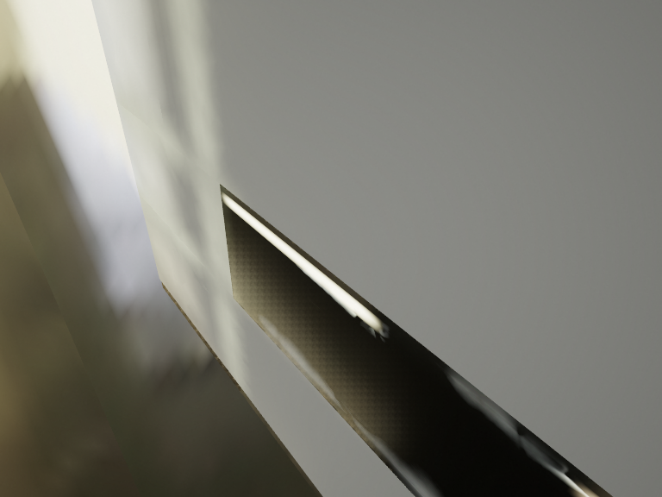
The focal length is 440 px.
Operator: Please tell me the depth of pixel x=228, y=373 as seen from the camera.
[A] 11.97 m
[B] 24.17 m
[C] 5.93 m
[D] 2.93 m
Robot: [D] 2.93 m
